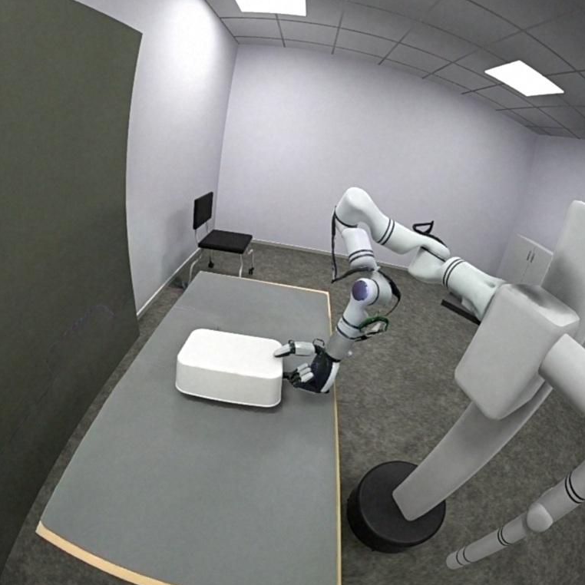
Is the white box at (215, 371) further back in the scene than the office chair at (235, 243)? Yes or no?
No

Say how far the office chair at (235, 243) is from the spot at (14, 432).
Just about 2166 mm.

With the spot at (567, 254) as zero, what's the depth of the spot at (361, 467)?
Just about 882 mm.

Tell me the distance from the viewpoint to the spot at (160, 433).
Looks like 571 mm.

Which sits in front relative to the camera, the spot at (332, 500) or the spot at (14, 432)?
The spot at (332, 500) is closer to the camera.

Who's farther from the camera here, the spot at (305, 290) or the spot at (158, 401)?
My answer is the spot at (305, 290).

